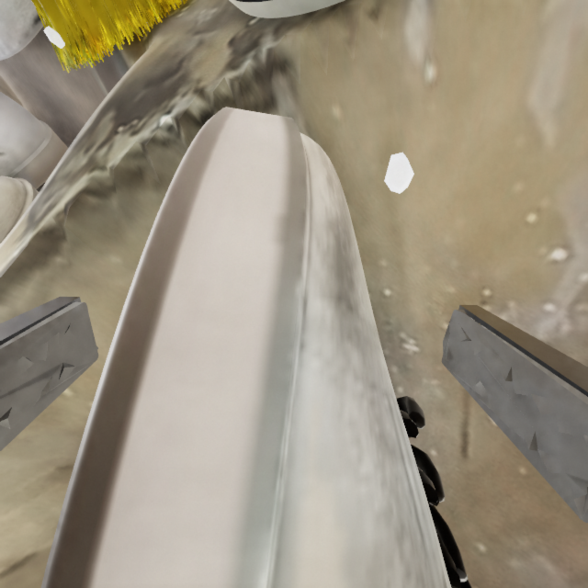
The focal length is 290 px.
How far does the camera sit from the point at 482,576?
0.142 metres

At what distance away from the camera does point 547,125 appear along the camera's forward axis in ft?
0.305

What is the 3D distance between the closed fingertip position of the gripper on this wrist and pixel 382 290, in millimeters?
85

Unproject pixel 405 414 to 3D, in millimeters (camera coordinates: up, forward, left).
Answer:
(-27, 64, -25)

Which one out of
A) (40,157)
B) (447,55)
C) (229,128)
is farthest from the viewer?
(40,157)

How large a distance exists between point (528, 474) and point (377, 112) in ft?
0.569

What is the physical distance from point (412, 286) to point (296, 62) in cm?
10.0

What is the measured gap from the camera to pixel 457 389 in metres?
0.146

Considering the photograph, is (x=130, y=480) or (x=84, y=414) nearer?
(x=130, y=480)

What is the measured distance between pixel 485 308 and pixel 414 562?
0.115m

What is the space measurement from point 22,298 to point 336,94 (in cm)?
13.0

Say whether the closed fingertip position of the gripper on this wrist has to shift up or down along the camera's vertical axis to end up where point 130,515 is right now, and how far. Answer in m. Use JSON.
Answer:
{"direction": "down", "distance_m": 0.016}

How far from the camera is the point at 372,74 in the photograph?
0.305ft

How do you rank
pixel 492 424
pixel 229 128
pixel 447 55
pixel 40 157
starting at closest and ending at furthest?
pixel 229 128
pixel 447 55
pixel 492 424
pixel 40 157

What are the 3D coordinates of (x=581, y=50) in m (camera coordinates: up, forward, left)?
(0.067, 0.080, -0.079)

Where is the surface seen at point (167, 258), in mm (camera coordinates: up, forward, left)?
(5, 42, 18)

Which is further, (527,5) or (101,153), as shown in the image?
(101,153)

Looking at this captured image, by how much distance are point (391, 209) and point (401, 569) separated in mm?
112

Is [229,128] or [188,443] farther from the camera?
[229,128]

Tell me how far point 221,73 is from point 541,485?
0.216 metres

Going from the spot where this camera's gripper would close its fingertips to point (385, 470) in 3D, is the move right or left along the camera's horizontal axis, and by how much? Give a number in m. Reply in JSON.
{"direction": "right", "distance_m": 0.019}

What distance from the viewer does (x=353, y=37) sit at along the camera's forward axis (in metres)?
0.087

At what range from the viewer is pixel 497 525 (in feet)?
0.467

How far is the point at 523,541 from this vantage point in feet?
0.451

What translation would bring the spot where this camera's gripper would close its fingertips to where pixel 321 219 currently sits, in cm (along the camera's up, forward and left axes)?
(2.3, -1.7, -1.0)

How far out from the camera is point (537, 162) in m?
0.100

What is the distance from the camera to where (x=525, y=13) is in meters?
0.078
